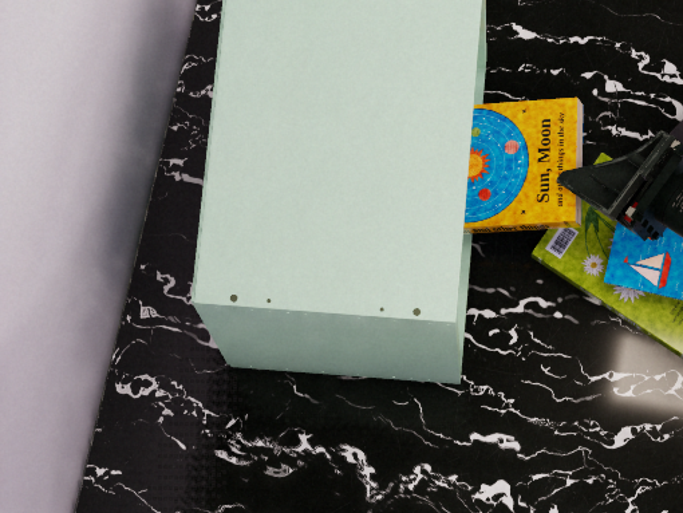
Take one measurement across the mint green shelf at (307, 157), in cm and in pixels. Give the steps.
True span: about 23.9 cm
Edge pixels: (207, 149), (468, 170)
Span in the image = sqrt((468 - 207)^2 + (170 - 149)^2) = 262 px
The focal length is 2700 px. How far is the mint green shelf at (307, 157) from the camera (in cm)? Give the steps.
Distance from the camera = focal length * true span / span in the image = 2700 * 23.9 / 262 = 246.3 cm
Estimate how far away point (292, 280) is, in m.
2.429
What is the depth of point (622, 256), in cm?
274.8
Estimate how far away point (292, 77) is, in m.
2.476
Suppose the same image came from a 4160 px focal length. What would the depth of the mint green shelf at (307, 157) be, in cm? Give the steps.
Distance from the camera = focal length * true span / span in the image = 4160 * 23.9 / 262 = 379.5 cm
